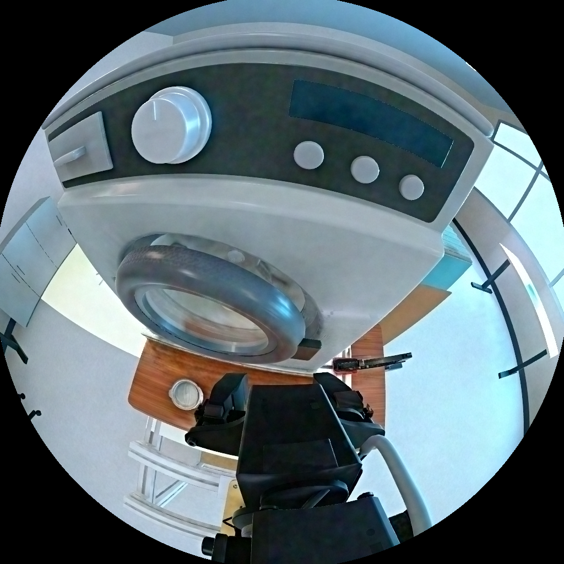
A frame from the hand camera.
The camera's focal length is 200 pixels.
the washing machine dial at 161,137 distance from viewpoint: 69 millimeters
depth of the round container at 185,391: 331 millimeters
measured depth of the clamp at 355,364: 367 millimeters
the washing machine door at 170,303 distance from lens: 208 millimeters
